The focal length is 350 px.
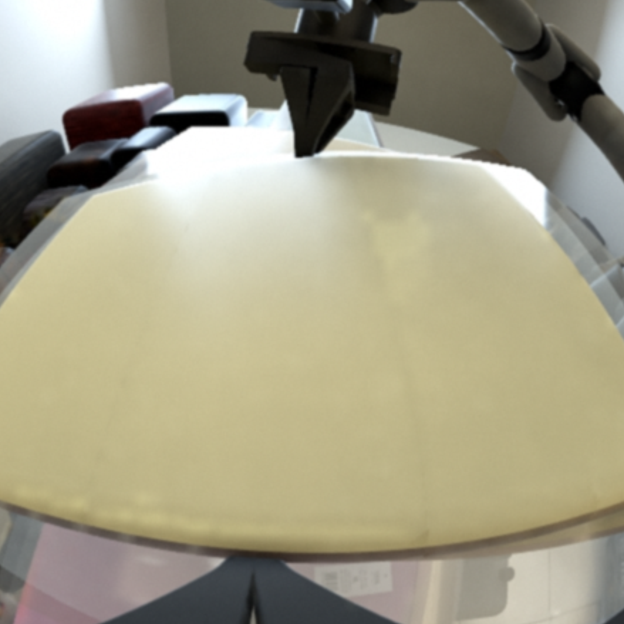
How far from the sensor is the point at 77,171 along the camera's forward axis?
120.0 centimetres

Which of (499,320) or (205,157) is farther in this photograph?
(205,157)

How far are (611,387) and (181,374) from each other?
13.7 centimetres

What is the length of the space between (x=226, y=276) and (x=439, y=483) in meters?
0.10

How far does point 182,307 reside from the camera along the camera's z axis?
11.2 cm

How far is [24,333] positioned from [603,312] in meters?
0.24

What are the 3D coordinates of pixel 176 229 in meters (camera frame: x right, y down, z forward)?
(-0.062, -0.040, 0.153)

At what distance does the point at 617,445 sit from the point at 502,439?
0.142 feet

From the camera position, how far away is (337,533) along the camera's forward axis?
0.06 m

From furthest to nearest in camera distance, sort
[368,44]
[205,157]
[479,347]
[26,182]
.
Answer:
1. [26,182]
2. [205,157]
3. [368,44]
4. [479,347]

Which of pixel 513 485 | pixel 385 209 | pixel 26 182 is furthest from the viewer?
pixel 26 182

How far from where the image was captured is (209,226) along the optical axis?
15.1cm

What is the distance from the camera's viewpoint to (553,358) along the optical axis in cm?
9.4

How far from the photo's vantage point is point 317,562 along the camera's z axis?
0.06m

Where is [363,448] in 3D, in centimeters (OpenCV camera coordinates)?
(1.2, 3.1, 7.6)

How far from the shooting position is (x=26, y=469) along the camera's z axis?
0.221ft

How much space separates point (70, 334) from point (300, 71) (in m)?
0.20

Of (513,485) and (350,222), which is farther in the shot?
(350,222)

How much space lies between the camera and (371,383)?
0.09 metres

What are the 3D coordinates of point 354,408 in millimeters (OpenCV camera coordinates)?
(11, 23, 83)

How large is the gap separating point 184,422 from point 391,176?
6.59 inches

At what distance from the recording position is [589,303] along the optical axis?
0.11m

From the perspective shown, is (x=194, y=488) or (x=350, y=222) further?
(x=350, y=222)
